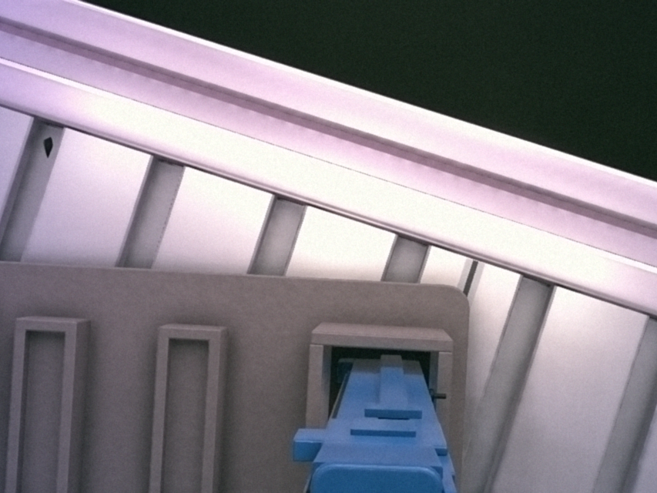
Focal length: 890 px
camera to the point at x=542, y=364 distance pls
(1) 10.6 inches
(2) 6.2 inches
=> 1
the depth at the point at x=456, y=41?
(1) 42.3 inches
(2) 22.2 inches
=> 1
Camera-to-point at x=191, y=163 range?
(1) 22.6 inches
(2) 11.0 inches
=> 2
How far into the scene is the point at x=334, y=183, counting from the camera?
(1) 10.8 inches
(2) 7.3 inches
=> 1
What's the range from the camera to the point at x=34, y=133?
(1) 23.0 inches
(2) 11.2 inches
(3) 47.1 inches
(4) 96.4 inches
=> 2
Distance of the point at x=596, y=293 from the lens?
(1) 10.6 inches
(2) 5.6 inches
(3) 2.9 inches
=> 1
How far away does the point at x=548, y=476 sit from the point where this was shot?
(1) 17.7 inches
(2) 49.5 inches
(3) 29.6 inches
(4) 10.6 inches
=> 4
